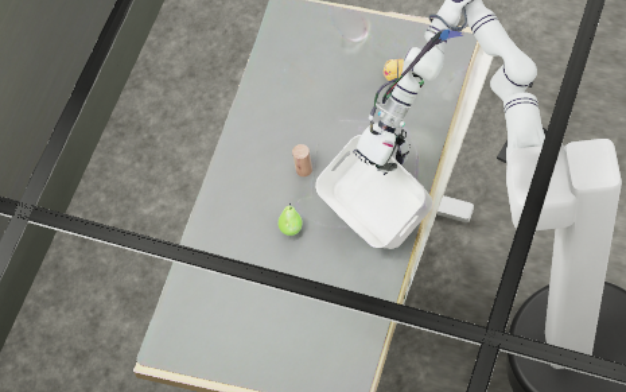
Prompt: Calculate the distance from the surface at (348, 235) to the wooden cylinder at (303, 167).
Response: Approximately 0.22 m.

Prompt: Report the point-to-point distance between the surface at (272, 252) and the green pear at (286, 224).
Response: Approximately 0.09 m.

Prompt: Depth reading at the wooden cylinder at (303, 167)?
Response: Approximately 4.11 m.

Prompt: Is the surface at (86, 10) at less than 10 m from the camera? Write 1 for yes and 0 for no.
Response: 1

Prompt: Can you measure the surface at (178, 349) to the surface at (86, 10)?
Response: Approximately 1.38 m.

